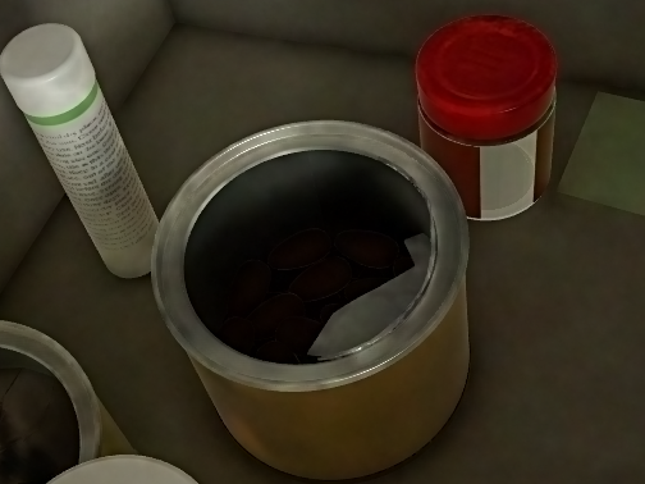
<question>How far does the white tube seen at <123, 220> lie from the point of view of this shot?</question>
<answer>About 32.0 cm</answer>
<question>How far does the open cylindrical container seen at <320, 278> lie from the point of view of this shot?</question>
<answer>About 31.2 cm</answer>
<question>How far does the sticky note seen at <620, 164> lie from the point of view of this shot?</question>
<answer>About 34.3 cm</answer>
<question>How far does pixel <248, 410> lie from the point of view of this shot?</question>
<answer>About 26.2 cm</answer>
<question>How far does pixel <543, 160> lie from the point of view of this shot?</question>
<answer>About 32.3 cm</answer>
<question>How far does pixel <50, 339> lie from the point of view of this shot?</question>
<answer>About 26.0 cm</answer>
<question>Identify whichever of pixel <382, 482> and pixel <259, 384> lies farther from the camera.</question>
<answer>Pixel <382, 482></answer>
